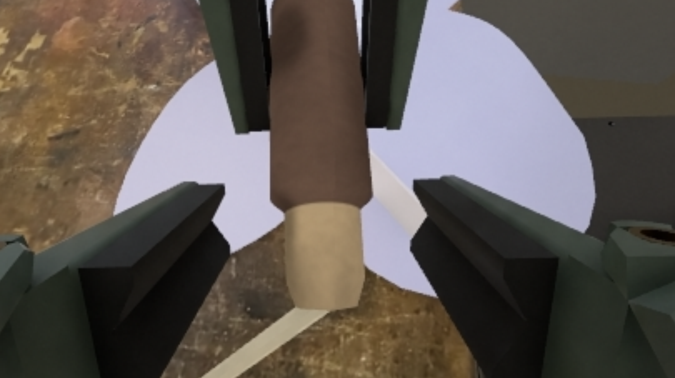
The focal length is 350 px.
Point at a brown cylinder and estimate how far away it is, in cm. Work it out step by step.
Location: (305, 87)
Opposite edges: (270, 143), (368, 143)
Size in pixels = 368 − 270 = 98 px
Physical size ≈ 3.2 cm
Depth = focal length × physical size ÷ size in pixels = 350 × 3.2 ÷ 98 = 11.4 cm
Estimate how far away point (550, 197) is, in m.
0.254
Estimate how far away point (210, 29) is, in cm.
10.0
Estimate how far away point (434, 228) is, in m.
0.091
